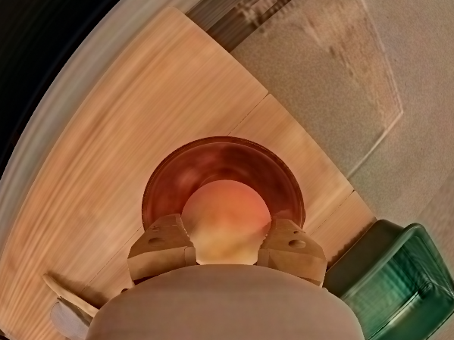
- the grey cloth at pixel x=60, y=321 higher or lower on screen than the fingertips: lower
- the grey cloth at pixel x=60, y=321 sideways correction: left 29 cm
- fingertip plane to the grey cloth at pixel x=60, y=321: 6 cm
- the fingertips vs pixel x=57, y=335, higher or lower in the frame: higher
